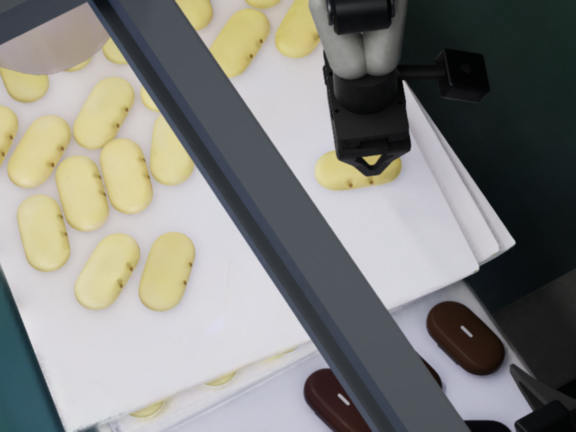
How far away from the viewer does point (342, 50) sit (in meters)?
2.207

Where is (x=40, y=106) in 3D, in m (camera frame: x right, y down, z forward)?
(-0.237, -0.105, 2.441)

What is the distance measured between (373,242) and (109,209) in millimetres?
250

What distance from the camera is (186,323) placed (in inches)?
91.19

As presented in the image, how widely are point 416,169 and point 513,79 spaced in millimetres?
1034

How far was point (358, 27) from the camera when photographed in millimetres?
2191

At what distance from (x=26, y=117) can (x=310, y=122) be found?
0.895 feet

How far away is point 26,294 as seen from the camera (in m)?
2.339

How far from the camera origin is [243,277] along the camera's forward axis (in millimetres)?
2338

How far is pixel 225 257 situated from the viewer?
7.706 feet

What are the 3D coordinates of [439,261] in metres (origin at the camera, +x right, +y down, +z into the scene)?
(0.139, 0.042, 2.336)

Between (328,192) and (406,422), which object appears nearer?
(406,422)

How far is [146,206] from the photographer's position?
2.378 m

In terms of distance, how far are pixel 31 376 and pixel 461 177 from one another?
0.445m

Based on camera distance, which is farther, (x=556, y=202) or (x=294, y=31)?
(x=556, y=202)

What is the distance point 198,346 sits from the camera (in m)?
2.304
